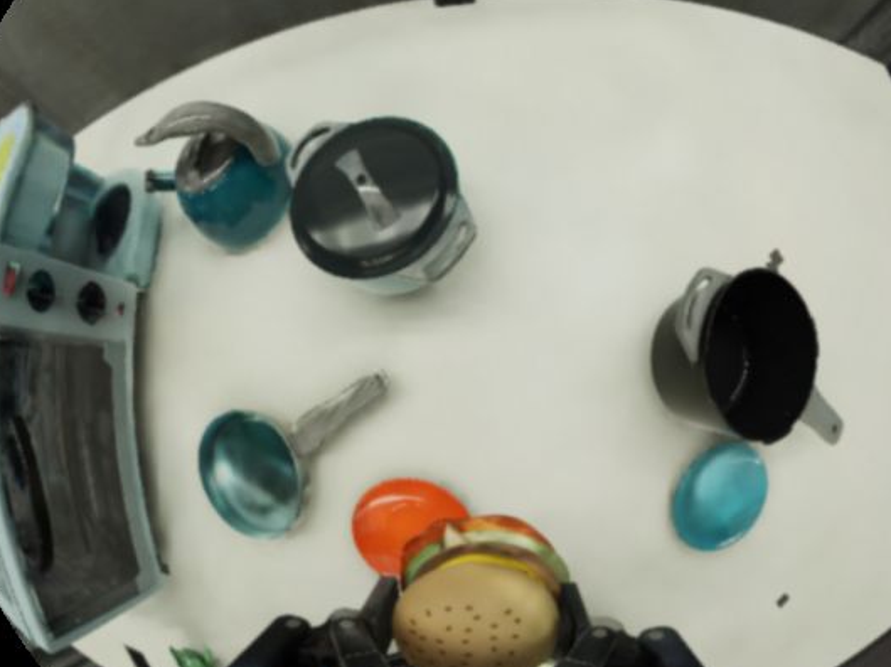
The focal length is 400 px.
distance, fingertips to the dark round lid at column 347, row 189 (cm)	23.4
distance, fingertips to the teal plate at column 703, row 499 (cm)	22.8
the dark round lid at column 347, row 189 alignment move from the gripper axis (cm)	left: 8.4, up: 21.4
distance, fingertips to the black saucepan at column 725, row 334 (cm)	27.1
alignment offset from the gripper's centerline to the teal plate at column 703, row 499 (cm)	right: 18.3, down: 1.1
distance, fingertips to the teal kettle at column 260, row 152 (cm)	32.9
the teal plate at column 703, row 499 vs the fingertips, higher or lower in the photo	higher
